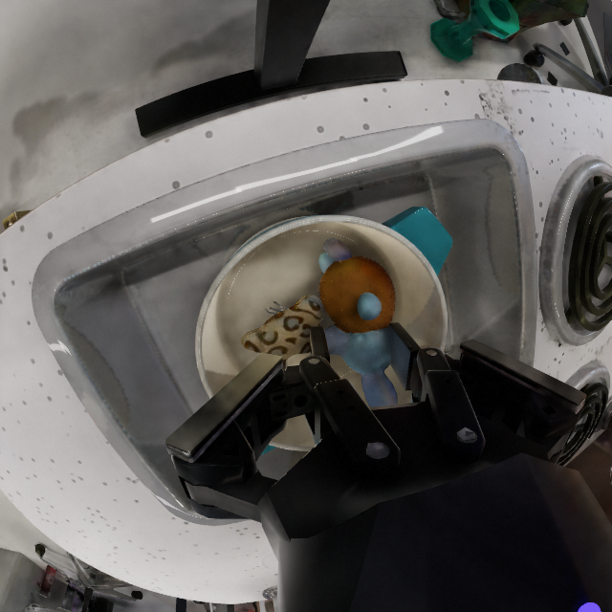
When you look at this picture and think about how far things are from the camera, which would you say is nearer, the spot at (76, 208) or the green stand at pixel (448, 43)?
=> the spot at (76, 208)
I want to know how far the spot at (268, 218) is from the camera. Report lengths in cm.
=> 17.9 centimetres
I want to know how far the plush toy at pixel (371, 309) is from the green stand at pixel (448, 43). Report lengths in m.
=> 0.857 metres
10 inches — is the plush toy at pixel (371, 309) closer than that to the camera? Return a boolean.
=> true
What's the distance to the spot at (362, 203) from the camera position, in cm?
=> 18.5 centimetres
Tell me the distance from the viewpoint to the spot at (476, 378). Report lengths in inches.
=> 4.5 inches
